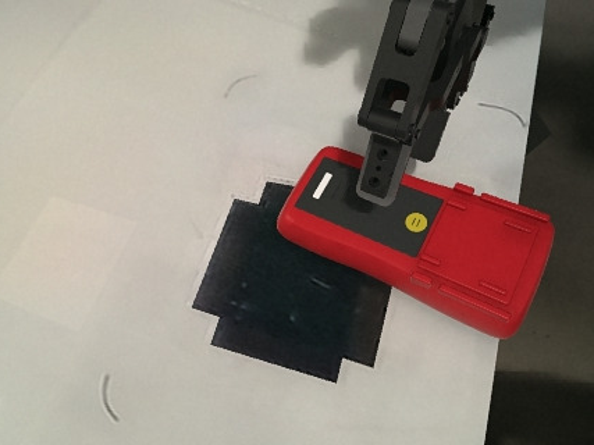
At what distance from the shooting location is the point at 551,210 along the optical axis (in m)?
1.127

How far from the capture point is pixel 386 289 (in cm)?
34.2

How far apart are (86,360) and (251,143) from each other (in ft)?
0.797

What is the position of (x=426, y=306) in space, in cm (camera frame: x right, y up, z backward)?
(9.7, -6.3, -33.2)

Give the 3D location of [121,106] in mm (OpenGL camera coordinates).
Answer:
(-197, 131, -485)

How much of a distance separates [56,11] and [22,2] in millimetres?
74

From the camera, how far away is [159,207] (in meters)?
0.415

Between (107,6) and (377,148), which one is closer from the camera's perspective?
(377,148)

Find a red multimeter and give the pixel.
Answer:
(434, 237)

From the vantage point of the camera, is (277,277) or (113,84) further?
(113,84)

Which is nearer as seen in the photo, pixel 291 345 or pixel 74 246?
pixel 291 345

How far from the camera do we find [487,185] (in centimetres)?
36.6

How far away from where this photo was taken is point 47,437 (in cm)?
33.7

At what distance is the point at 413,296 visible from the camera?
32.5 centimetres

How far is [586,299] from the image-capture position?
3.352 ft

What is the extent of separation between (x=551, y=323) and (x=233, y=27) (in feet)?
3.093

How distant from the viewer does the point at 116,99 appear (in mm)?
491

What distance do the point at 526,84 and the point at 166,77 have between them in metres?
0.370
